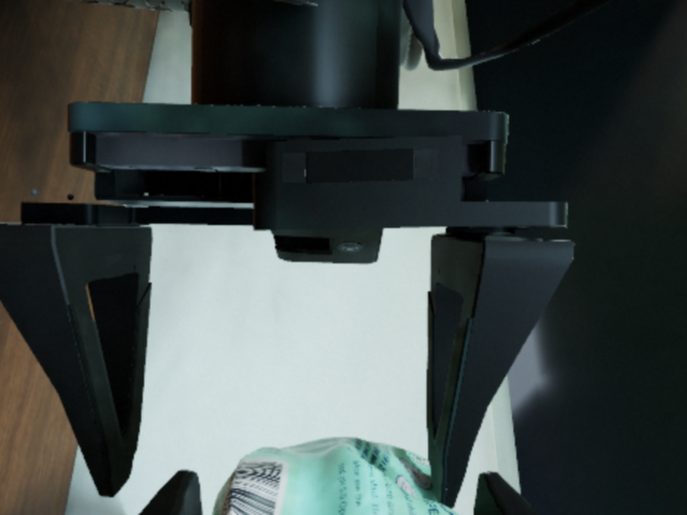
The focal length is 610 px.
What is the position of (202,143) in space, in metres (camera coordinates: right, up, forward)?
(-0.033, 0.026, 0.141)

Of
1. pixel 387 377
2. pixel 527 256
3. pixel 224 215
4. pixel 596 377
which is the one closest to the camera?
pixel 527 256

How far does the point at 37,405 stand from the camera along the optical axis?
46.3 centimetres

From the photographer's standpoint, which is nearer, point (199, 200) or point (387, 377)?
point (199, 200)

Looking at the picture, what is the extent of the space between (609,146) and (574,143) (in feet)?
0.131

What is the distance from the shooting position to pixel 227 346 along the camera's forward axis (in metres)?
0.571

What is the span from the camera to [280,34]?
13.9 cm

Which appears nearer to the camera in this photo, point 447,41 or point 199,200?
point 199,200

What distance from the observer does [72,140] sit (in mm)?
137

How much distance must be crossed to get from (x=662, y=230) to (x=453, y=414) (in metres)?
0.603

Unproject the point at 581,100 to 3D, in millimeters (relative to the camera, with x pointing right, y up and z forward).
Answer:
(286, 188, 739)

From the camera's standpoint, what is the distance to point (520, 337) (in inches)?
5.67

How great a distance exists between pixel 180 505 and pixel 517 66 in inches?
29.40

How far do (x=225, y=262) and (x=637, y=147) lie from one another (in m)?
0.484

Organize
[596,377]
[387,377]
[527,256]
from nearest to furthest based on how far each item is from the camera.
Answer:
1. [527,256]
2. [387,377]
3. [596,377]

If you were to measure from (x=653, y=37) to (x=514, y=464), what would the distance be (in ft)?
1.872

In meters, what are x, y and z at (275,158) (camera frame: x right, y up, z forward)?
(-0.015, 0.022, 0.133)

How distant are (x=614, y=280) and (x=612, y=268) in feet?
0.044

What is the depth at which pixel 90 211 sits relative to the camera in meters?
0.156

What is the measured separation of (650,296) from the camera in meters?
0.630

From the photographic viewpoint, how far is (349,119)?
0.446 ft

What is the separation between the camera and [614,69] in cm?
76.0
